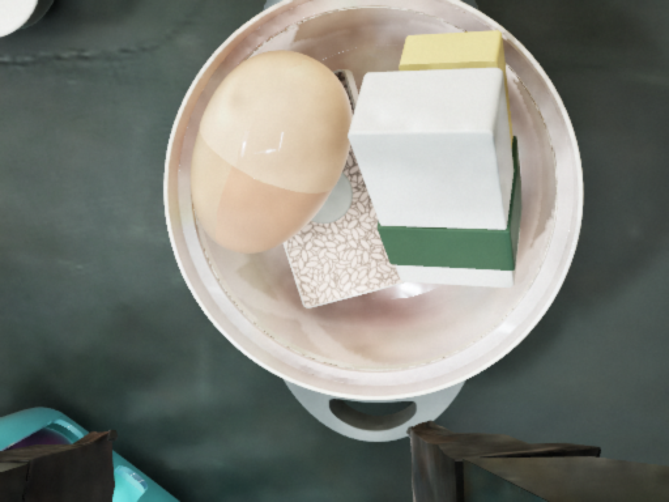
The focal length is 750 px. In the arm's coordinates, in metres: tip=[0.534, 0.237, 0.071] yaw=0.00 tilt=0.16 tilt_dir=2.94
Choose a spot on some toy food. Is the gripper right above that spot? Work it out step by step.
Toy food: pixel (252, 203)
Where the gripper would land: (360, 265)
Error right in the picture ≈ -0.024 m
Error up in the picture ≈ 0.026 m
Picture right, in the arm's axes = (cos(yaw), sin(yaw)) = (cos(0.00), sin(0.00)) = (1.000, 0.000)
Picture up, in the arm's axes = (-sin(yaw), cos(yaw)) = (0.000, 1.000)
Move = error right × picture right + error up × picture up = -0.024 × (1.000, 0.000) + 0.026 × (0.000, 1.000) = (-0.024, 0.026) m
Goal = tip + move = (0.534, 0.237) + (-0.024, 0.026) = (0.510, 0.263) m
Length of the move = √((-0.024)² + 0.026²) = 0.035 m
Lined up (within 0.02 m)? 0.035 ≥ 0.02, so no
